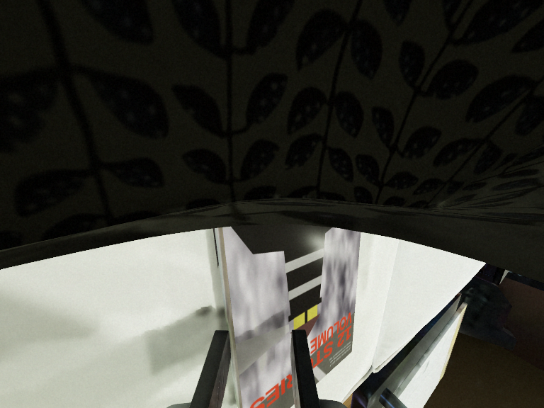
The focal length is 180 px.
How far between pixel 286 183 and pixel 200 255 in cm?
6.3

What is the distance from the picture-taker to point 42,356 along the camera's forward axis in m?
0.075

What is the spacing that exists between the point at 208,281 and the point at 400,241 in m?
0.293

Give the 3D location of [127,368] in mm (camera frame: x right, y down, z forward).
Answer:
(-74, 84, 92)

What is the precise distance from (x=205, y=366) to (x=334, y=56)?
13.2cm

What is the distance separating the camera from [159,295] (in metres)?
0.094

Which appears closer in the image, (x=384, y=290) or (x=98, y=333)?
(x=98, y=333)

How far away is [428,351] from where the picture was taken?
2.652 ft

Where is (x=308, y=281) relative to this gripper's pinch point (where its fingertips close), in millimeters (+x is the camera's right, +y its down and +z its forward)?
(29, -24, 17)

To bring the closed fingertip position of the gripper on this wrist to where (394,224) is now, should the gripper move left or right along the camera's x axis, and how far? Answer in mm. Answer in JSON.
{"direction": "right", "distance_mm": 20}

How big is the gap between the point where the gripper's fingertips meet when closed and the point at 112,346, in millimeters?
71

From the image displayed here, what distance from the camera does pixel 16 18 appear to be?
0.034m

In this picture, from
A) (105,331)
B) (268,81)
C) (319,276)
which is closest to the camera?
(268,81)

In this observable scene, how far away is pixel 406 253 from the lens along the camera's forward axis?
291mm

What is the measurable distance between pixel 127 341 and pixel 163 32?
12.9 centimetres

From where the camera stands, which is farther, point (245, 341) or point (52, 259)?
point (245, 341)

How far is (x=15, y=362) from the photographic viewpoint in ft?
0.234

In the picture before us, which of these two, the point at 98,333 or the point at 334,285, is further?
the point at 334,285

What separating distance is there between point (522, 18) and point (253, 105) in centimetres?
9.6

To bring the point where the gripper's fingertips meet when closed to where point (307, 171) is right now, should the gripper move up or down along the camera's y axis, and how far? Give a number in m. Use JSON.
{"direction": "up", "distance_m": 0.087}

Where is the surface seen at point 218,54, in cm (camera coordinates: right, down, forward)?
(-1.6, -4.5, 5.4)

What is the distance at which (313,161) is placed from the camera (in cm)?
8.1

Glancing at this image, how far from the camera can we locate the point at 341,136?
0.264ft

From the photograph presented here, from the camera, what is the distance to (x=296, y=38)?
0.061 meters

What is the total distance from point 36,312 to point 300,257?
0.116 m

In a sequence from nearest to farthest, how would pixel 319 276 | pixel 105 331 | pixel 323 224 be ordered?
pixel 323 224 < pixel 105 331 < pixel 319 276

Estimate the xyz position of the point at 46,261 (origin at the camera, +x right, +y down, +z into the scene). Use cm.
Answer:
(-8.9, 2.3, 7.1)
